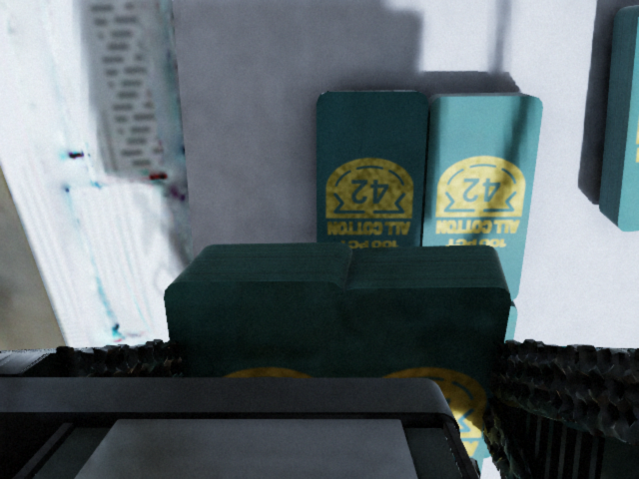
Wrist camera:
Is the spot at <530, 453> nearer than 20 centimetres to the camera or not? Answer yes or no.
Yes.
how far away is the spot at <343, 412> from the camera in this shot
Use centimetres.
5.2 centimetres.
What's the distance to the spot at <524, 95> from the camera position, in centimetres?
17.8 centimetres.
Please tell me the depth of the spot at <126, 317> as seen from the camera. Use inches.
9.3 inches.
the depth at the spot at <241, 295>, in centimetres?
11.0 centimetres.
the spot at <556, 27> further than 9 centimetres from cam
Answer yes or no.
Yes.
